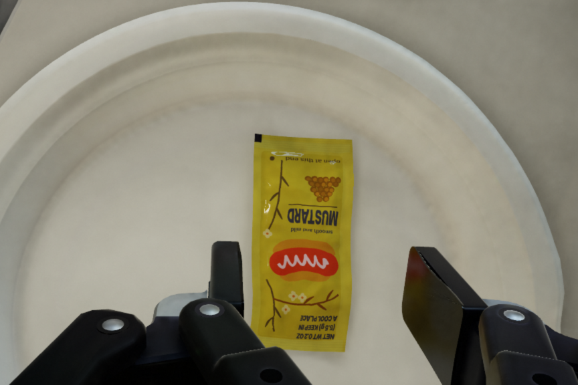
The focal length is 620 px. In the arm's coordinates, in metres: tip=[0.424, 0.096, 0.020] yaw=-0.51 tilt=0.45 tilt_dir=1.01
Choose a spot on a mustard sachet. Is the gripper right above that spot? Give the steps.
Mustard sachet: pixel (302, 179)
Going straight down, the gripper lands at: (287, 277)
Offset right in the image ≈ 0.006 m
Offset up in the image ≈ 0.037 m
Image right, in the arm's axes = (cos(yaw), sin(yaw)) = (cos(-0.51), sin(-0.51)) = (0.873, -0.488)
Image up, in the arm's axes = (-sin(yaw), cos(yaw)) = (0.488, 0.873)
Move = offset right * image right + offset up * image up = 0.006 * (0.873, -0.488) + 0.037 * (0.488, 0.873) = (0.023, 0.029) m
New position = tip + move = (0.424, 0.096) + (0.023, 0.029) = (0.447, 0.125) m
Distance to move = sqrt(0.023^2 + 0.029^2) = 0.037 m
Lined up (within 0.02 m)? 0.037 >= 0.02, so no
